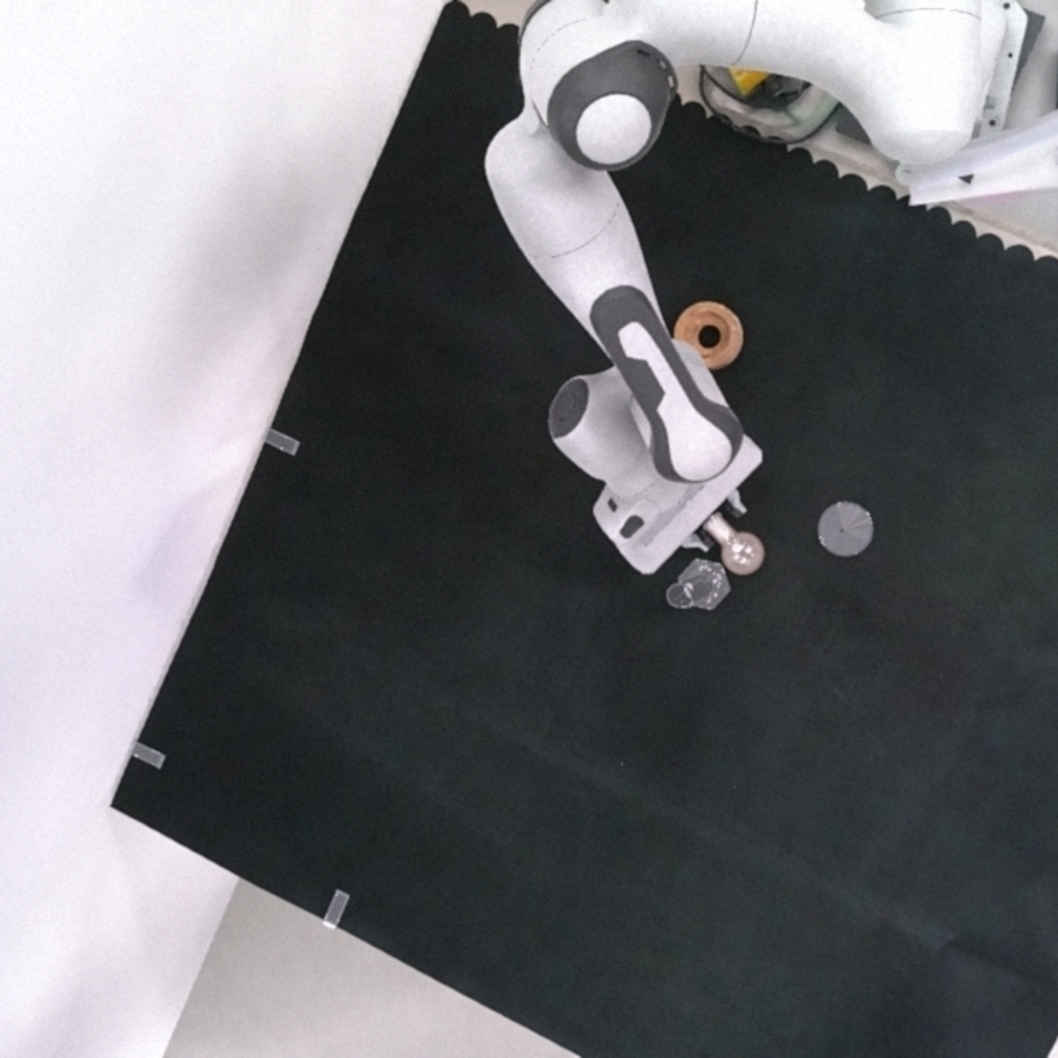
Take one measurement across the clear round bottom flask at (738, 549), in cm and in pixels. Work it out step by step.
Physical size ≈ 8.5 cm
Opposite edges: (704, 527), (760, 564)
Apparent size = √((760 − 704)² + (564 − 527)²) = 67 px
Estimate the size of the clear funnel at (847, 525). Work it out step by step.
Physical size ≈ 6.5 cm
Opposite edges: (826, 548), (864, 509)
Apparent size = √((864 − 826)² + (548 − 509)²) = 54 px
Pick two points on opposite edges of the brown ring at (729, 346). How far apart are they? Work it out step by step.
Physical size ≈ 8.3 cm
Opposite edges: (686, 310), (736, 356)
Apparent size = √((736 − 686)² + (356 − 310)²) = 68 px
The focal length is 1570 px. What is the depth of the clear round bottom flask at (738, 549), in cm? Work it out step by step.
Depth = focal length × physical size / apparent size = 1570 × 8.5 / 67 = 199.2 cm
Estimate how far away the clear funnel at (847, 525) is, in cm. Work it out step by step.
Depth = focal length × physical size / apparent size = 1570 × 6.5 / 54 = 189.0 cm
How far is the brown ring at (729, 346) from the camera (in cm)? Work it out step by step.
Depth = focal length × physical size / apparent size = 1570 × 8.3 / 68 = 191.6 cm
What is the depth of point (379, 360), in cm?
199.5
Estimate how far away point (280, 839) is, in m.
2.037
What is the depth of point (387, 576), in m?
2.001
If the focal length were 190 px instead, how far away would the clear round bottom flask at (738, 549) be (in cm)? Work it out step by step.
Depth = focal length × physical size / apparent size = 190 × 8.5 / 67 = 24.1 cm
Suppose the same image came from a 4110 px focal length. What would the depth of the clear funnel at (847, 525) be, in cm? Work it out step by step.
Depth = focal length × physical size / apparent size = 4110 × 6.5 / 54 = 494.7 cm
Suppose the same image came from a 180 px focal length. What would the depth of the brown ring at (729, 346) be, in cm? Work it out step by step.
Depth = focal length × physical size / apparent size = 180 × 8.3 / 68 = 22.0 cm
